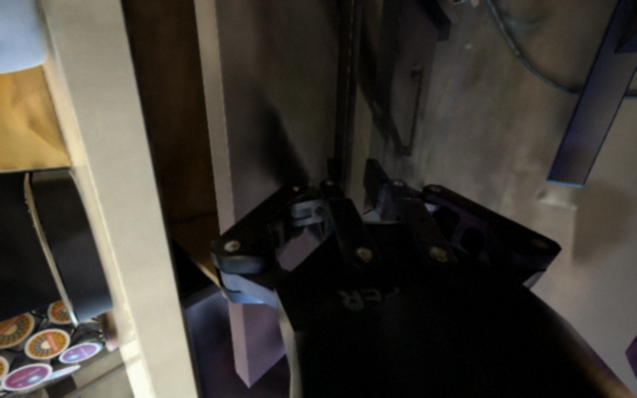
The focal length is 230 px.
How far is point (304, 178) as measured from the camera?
0.170 metres

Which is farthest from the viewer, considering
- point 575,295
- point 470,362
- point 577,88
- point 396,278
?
point 575,295

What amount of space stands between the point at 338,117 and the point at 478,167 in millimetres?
760

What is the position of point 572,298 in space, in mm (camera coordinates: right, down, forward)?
(723, 284, 648)

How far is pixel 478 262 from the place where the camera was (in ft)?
0.278

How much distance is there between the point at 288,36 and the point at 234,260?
128 millimetres

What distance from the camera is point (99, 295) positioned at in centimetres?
29.4

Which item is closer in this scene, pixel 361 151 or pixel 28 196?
pixel 361 151

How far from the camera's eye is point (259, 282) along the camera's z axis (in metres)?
0.080

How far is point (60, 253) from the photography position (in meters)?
0.258

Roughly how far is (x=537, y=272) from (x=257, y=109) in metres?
0.148

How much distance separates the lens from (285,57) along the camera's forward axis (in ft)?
0.440

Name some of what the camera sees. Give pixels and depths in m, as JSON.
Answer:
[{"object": "coffee pod", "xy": [39, 371], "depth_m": 0.367}]

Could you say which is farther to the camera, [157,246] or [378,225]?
[157,246]

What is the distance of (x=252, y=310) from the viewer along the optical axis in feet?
0.522

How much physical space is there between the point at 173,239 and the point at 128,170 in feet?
0.552

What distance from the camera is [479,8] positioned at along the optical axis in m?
0.645

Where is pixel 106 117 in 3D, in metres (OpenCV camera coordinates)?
(-0.154, -0.059, 0.165)
